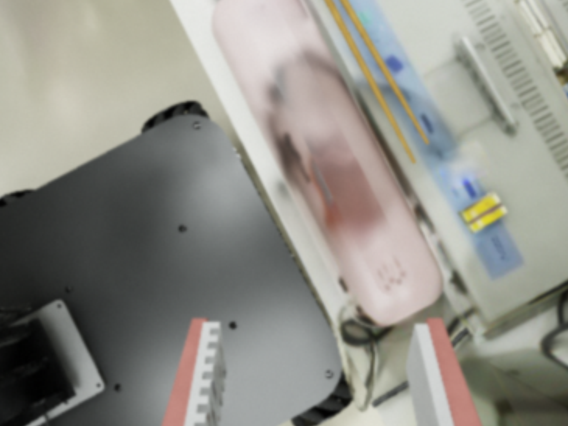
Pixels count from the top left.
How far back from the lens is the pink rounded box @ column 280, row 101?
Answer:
45.6 centimetres
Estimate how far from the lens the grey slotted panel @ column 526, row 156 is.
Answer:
45.7 centimetres
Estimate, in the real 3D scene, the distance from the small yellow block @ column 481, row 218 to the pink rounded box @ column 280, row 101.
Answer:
20.3 centimetres
